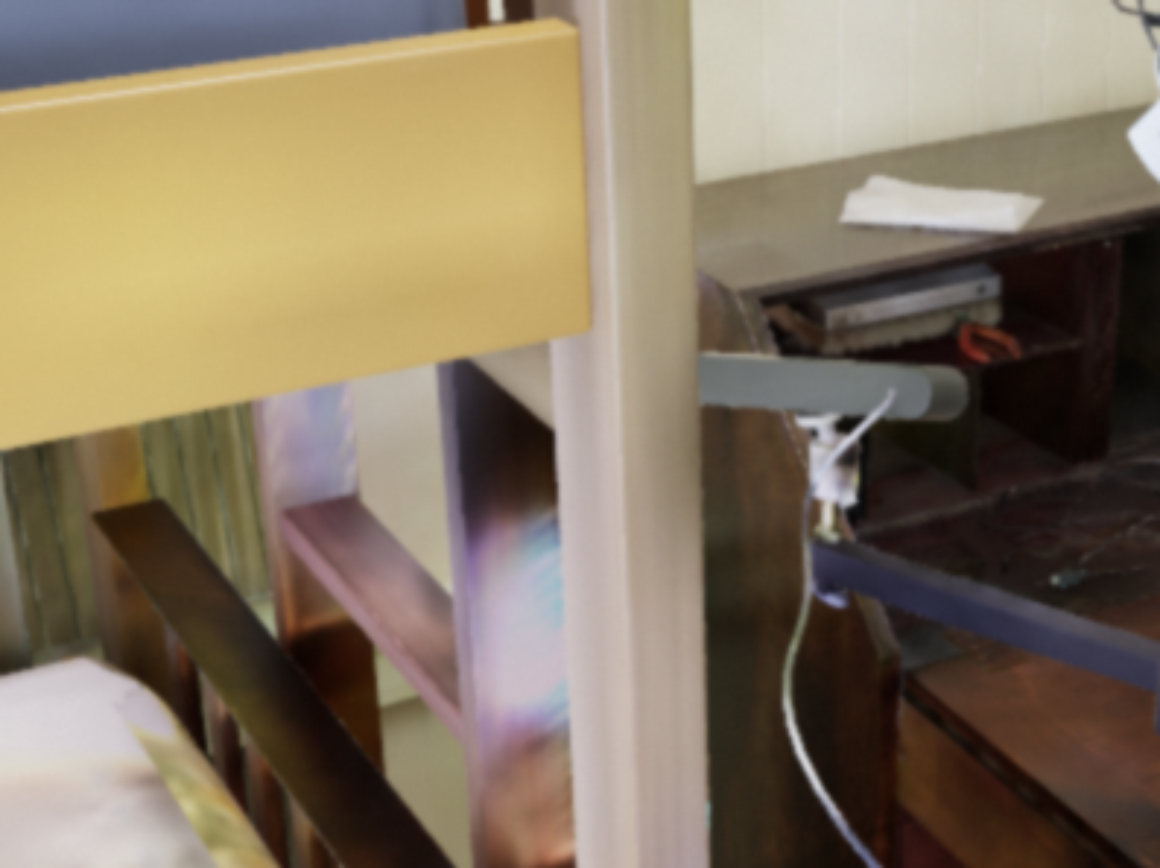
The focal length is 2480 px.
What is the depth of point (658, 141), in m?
1.000
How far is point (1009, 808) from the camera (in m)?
1.922
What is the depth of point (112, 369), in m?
0.938
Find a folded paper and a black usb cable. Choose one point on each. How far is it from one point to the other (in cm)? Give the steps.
Folded paper: pixel (898, 197), depth ~ 228.7 cm
Black usb cable: pixel (1065, 577), depth ~ 214.5 cm
Offset in the image plane ~ 37.5 cm
Depth offset = 228.7 - 214.5 = 14.2 cm
Straight-line distance = sqrt(offset in the image plane**2 + depth offset**2) = sqrt(37.5**2 + 14.2**2) = 40.1 cm
